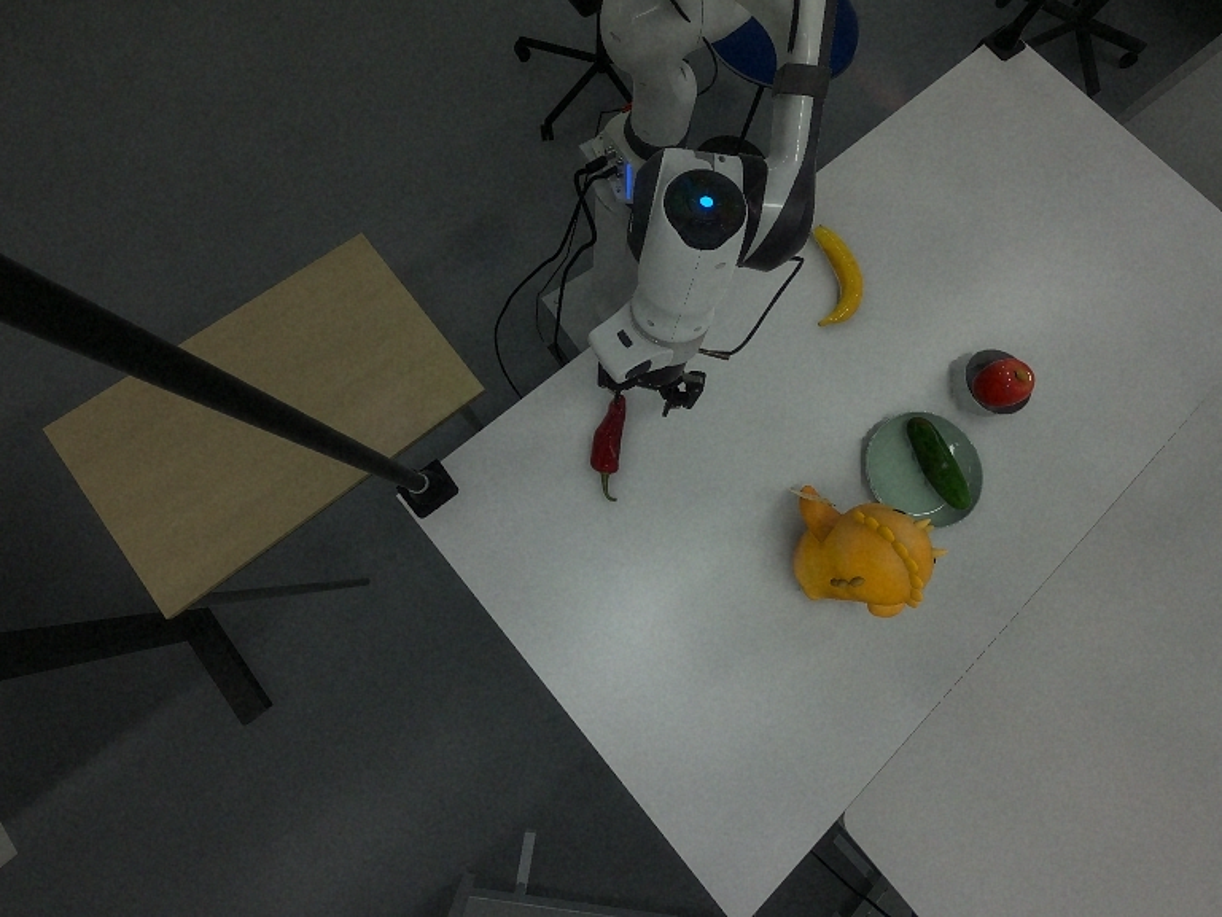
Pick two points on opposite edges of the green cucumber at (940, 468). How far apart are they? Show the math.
Actual size ~ 16.9 cm
Opposite edges: (914, 417), (961, 510)
Size in pixels = sqrt((961 - 914)**2 + (510 - 417)**2) = 104 px
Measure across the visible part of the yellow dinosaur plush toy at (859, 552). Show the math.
Actual size ~ 13.1 cm
Opposite edges: (848, 600), (872, 503)
Size in pixels = sqrt((872 - 848)**2 + (600 - 503)**2) = 100 px
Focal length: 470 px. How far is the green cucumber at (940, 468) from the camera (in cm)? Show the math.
Distance from the camera = focal length * actual size / size in pixels = 470 * 16.9 / 104 = 76.4 cm
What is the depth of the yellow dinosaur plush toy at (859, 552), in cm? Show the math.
Distance from the camera = focal length * actual size / size in pixels = 470 * 13.1 / 100 = 61.6 cm
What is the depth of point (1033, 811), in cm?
71.6
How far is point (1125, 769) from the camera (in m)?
0.74
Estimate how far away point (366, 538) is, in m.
1.46
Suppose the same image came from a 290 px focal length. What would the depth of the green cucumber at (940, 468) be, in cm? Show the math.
Distance from the camera = focal length * actual size / size in pixels = 290 * 16.9 / 104 = 47.1 cm
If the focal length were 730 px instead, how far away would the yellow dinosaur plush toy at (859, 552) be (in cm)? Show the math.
Distance from the camera = focal length * actual size / size in pixels = 730 * 13.1 / 100 = 95.6 cm
